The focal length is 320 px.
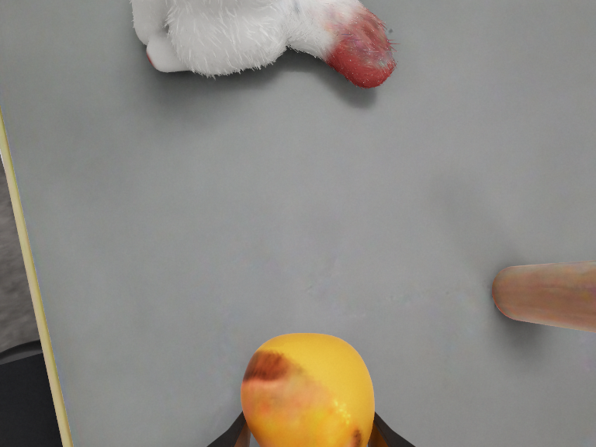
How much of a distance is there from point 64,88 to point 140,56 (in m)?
0.072

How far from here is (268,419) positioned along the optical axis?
14.3 cm

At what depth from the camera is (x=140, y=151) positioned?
27.3 centimetres

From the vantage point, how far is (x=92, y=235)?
10.18 inches

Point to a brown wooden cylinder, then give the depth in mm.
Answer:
(564, 285), 196 mm

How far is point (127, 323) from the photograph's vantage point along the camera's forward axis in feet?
0.810

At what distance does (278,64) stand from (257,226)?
0.153 meters

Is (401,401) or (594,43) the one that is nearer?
(401,401)

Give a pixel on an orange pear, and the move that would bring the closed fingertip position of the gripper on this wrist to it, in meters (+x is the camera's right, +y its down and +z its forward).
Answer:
(323, 386), offset (0.005, -0.034, -0.034)

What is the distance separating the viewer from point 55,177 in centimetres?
26.6

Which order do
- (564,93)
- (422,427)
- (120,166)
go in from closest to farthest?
(422,427) → (120,166) → (564,93)

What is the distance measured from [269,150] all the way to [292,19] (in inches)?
4.03

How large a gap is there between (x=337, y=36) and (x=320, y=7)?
2.5 centimetres

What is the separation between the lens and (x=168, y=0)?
0.232 metres

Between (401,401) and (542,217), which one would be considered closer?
(401,401)

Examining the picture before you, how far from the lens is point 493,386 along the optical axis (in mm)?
249

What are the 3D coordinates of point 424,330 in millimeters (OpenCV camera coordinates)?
(101, 86, 255)

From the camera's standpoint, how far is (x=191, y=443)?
0.233 metres

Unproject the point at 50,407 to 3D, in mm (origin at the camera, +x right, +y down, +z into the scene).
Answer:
(-246, 183, 317)
